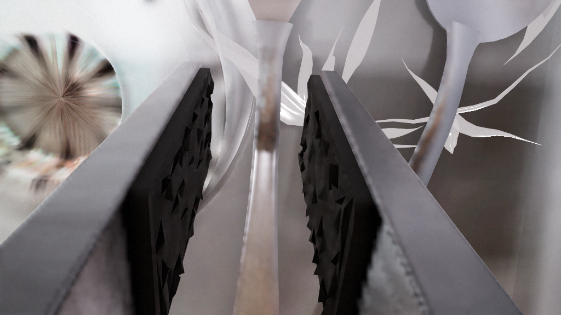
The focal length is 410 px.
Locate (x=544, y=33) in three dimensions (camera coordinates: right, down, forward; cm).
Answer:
(7.5, -3.5, 11.7)

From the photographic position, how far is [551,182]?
0.124 meters

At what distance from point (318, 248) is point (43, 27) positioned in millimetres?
106

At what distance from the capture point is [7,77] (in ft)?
0.414

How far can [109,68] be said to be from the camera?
127 mm

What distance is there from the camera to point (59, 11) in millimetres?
109

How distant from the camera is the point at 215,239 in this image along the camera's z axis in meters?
0.125

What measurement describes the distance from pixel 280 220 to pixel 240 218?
12 mm

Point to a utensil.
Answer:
[258, 258]

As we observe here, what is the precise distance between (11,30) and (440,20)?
0.118m

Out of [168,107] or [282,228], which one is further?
[282,228]

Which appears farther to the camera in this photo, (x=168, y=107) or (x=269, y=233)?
(x=269, y=233)

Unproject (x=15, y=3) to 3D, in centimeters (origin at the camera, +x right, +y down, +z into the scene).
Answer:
(-6.9, -4.0, 10.8)

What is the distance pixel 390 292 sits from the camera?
37mm

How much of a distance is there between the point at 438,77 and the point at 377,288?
0.305 feet

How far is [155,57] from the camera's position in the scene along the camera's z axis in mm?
111

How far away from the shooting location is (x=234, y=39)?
0.116 m
